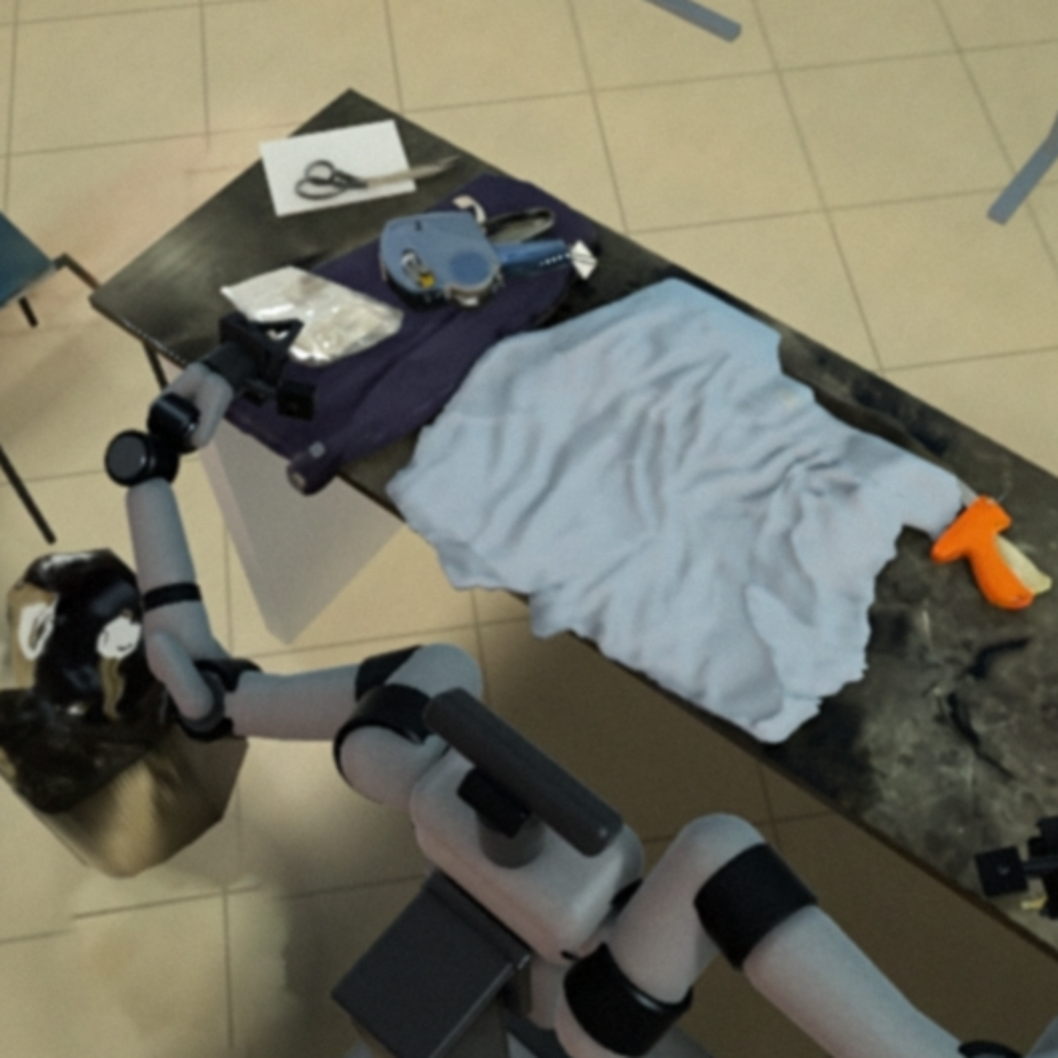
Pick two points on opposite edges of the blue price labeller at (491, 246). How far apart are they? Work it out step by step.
Actual size: about 23.5 cm
Edge pixels: (386, 280), (552, 227)
Size in the image = sqrt((552 - 386)^2 + (280 - 227)^2) = 174 px
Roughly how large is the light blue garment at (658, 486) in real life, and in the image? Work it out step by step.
Actual size: about 57.3 cm
Edge pixels: (471, 372), (867, 613)
Size in the image = sqrt((867 - 471)^2 + (613 - 372)^2) = 464 px
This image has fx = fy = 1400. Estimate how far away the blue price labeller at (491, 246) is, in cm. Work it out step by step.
Distance = focal length * actual size / size in the image = 1400 * 23.5 / 174 = 189.1 cm
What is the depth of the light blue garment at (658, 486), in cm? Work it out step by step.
Distance = focal length * actual size / size in the image = 1400 * 57.3 / 464 = 172.9 cm
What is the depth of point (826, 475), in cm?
167.0
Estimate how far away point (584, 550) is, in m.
1.652
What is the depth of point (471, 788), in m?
1.073
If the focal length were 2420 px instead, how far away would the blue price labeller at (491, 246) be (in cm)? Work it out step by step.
Distance = focal length * actual size / size in the image = 2420 * 23.5 / 174 = 326.8 cm
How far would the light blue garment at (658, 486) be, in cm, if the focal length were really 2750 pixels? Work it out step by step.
Distance = focal length * actual size / size in the image = 2750 * 57.3 / 464 = 339.6 cm
